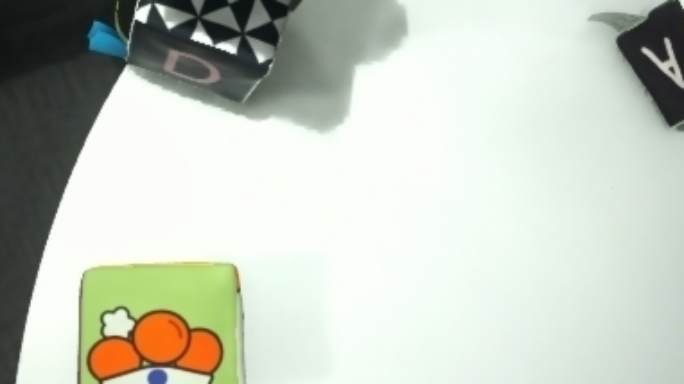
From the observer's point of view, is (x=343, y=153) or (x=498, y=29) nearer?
(x=343, y=153)

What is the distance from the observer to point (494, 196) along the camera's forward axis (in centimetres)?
51.2

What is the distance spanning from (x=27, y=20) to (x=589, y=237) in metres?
0.97

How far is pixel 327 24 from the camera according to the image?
1.640ft

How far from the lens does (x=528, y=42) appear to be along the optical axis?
1.758ft

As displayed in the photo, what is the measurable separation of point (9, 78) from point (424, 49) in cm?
85.4

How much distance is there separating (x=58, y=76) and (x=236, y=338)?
2.988 ft

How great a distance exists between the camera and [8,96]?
3.747ft

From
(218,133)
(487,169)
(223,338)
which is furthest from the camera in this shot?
(487,169)

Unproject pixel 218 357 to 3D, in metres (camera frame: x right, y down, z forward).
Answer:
(-0.062, 0.083, 0.376)

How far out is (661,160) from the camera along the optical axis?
54.9cm

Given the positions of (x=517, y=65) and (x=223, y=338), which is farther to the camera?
(x=517, y=65)

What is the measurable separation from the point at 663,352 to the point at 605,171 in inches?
5.27

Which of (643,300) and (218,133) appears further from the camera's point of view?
(643,300)

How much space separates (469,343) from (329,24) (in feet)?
0.76

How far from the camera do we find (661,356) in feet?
1.73

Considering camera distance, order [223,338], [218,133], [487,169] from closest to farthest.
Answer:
1. [223,338]
2. [218,133]
3. [487,169]

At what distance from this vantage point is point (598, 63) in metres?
0.55

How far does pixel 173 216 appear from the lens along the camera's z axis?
0.46 meters

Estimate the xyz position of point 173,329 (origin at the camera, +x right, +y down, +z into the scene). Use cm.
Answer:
(-8.3, 6.8, 37.1)

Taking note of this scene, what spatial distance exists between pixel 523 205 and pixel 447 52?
11.9 centimetres

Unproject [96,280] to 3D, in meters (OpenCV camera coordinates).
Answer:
(-0.120, 0.043, 0.366)

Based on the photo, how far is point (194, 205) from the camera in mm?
462
